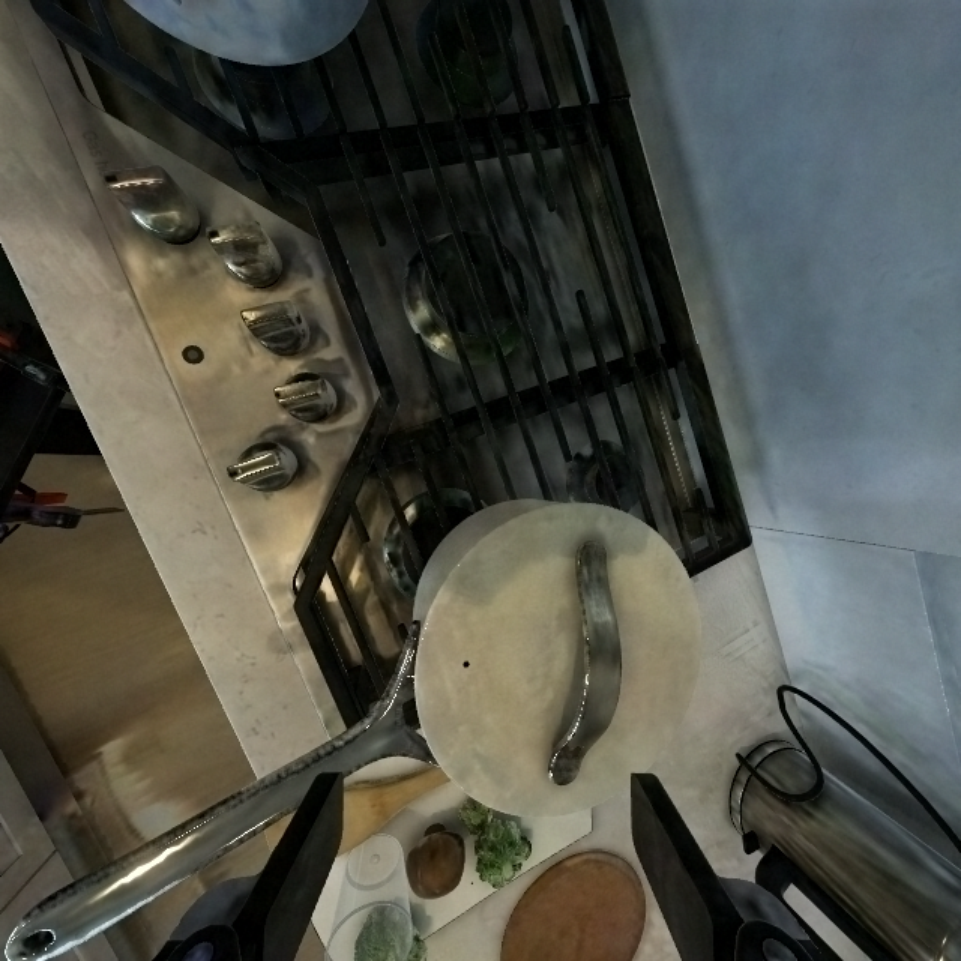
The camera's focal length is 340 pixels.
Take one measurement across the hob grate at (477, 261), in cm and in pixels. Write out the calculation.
True size ≈ 26.2 cm
Edges: (437, 142), (525, 403)
Size in the image = √((525 − 437)² + (403 − 142)²) = 275 px
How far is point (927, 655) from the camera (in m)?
0.334
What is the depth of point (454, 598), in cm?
20.0
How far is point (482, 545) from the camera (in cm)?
20.4
